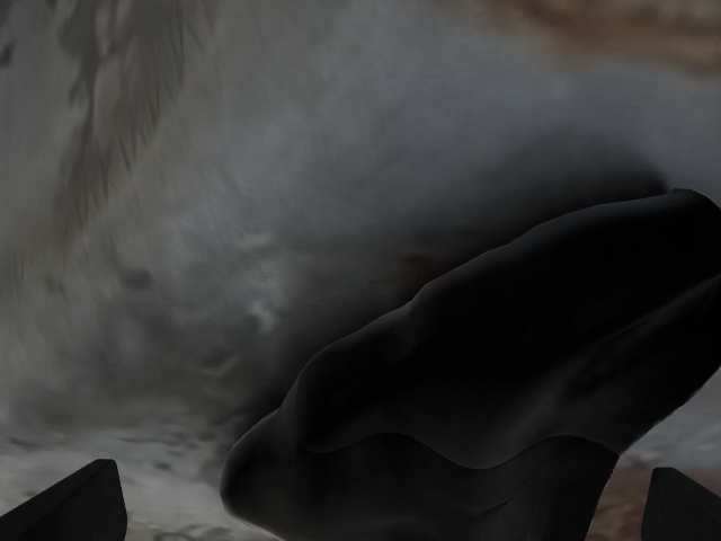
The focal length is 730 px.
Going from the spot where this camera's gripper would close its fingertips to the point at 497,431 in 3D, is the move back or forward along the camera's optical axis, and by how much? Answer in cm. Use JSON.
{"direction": "back", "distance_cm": 2.6}

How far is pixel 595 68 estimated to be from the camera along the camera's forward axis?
70 millimetres

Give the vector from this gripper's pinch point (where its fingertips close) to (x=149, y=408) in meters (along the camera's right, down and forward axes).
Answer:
(-0.039, -0.012, 0.007)

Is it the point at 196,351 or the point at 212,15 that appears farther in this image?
the point at 196,351

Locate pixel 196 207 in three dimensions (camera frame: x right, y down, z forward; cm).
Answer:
(-2.0, -0.8, 8.9)

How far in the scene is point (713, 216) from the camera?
0.070m

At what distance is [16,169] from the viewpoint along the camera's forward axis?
0.429 feet

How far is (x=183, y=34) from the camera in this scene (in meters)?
0.083

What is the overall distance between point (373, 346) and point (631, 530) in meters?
0.097

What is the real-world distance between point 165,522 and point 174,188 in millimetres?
106

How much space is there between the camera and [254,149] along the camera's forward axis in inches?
3.11

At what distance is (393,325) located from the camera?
98mm

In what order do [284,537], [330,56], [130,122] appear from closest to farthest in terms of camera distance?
[330,56] < [130,122] < [284,537]

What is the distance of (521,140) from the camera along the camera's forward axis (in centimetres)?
7.7

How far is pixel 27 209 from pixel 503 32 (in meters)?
0.090

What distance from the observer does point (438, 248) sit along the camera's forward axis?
9.5cm

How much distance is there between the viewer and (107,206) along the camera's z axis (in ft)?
0.329

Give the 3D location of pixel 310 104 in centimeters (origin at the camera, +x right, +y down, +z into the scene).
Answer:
(-0.5, -1.7, 7.3)

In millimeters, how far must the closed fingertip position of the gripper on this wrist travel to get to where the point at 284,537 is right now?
24

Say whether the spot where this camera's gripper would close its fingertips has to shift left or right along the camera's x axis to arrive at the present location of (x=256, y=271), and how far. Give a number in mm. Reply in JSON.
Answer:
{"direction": "left", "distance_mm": 17}

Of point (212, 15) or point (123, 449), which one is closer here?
point (212, 15)

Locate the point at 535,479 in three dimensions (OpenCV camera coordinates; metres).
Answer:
(0.027, 0.033, 0.113)

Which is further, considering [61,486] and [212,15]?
[61,486]

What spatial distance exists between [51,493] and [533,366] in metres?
0.067

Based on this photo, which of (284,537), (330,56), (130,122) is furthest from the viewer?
(284,537)

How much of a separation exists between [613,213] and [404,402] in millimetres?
38
